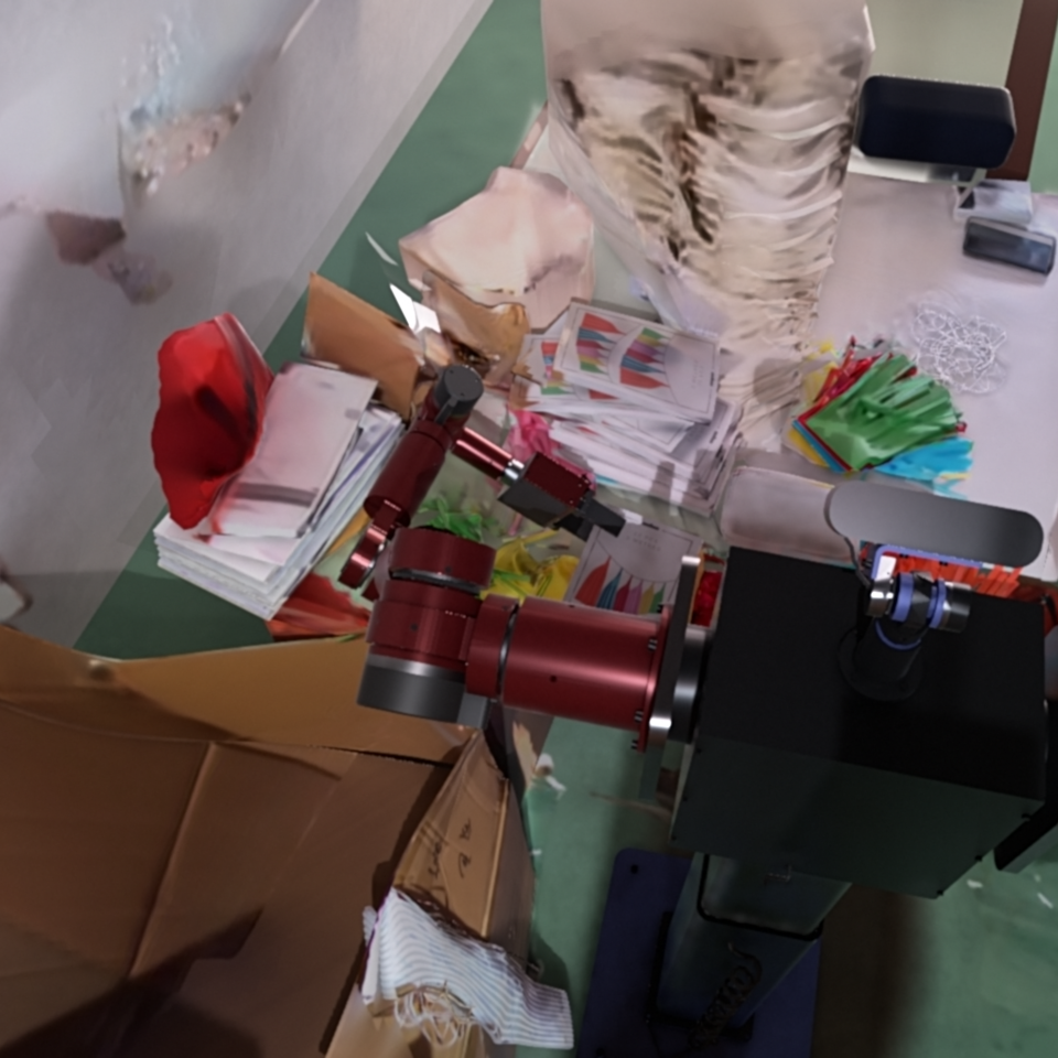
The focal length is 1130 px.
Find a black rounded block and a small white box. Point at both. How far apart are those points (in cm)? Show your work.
Black rounded block: at (981, 136), depth ≈ 210.7 cm
Small white box: at (992, 206), depth ≈ 210.8 cm
Gap in the image plane ≈ 13.3 cm
Depth gap = 210.8 - 210.7 = 0.1 cm
Total distance = sqrt(gap in the image plane^2 + depth gap^2) = sqrt(13.3^2 + 0.1^2) = 13.3 cm
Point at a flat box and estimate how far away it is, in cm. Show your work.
Location: (586, 348)
Edges: (559, 341), (717, 384)
Size in pixels = sqrt((717 - 559)^2 + (384 - 341)^2) = 164 px
Physical size ≈ 25.3 cm
Distance from the camera = focal length * physical size / size in pixels = 1130 * 25.3 / 164 = 174.3 cm
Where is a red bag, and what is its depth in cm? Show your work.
Location: (184, 441)
Edges: (154, 417), (263, 426)
Size in pixels = sqrt((263 - 154)^2 + (426 - 417)^2) = 109 px
Physical size ≈ 14.6 cm
Distance from the camera = focal length * physical size / size in pixels = 1130 * 14.6 / 109 = 151.4 cm
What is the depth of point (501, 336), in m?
1.78
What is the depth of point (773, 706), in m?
0.93
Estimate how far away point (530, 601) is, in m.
1.05
